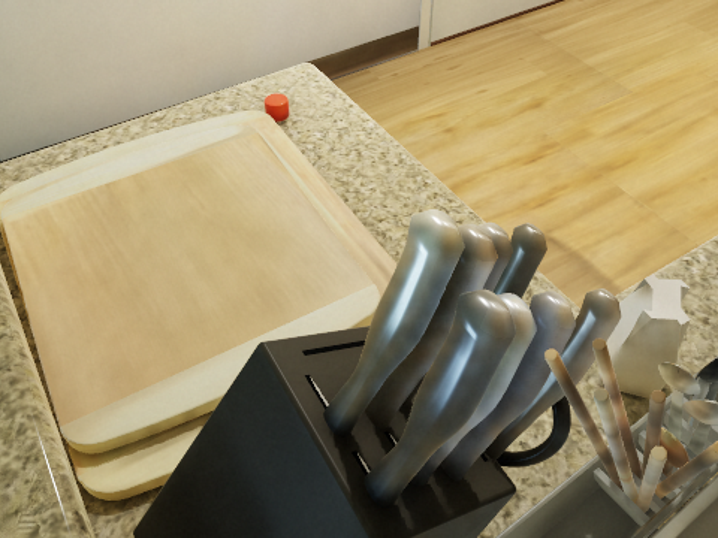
<question>From where this photo was taken, how far away is the knife at column 448, row 389 (millimetres)? Reply in plain English.</question>
<answer>Maybe 260 mm.</answer>
<question>From where this photo was taken, how far away is the spot at pixel column 706, row 499 (millimetres)? Reply in plain English.</question>
<answer>Maybe 460 mm.</answer>
<question>From where this photo was taken, how far away is the chopping board at column 132, row 347 (millimetres)? Reply in plain English.</question>
<answer>Maybe 577 mm.</answer>
<question>From where this photo was taken, how far away is the spoon at column 673, row 378 (millimetres)? Reply in plain English.</question>
<answer>Maybe 349 mm.</answer>
<question>From where this photo was taken, how far away is the spot at pixel column 609, row 459 (millimetres)? Reply in plain English.</question>
<answer>Maybe 372 mm.</answer>
<question>From where this photo was taken, how far away is the spot at pixel column 693, row 535 (millimetres)? Reply in plain English.</question>
<answer>Maybe 470 mm.</answer>
<question>How distant is the spoon at column 673, row 378 from the knife at column 448, row 389 (millimetres)? Reply in plain English.</question>
<answer>About 163 mm, straight-line.</answer>
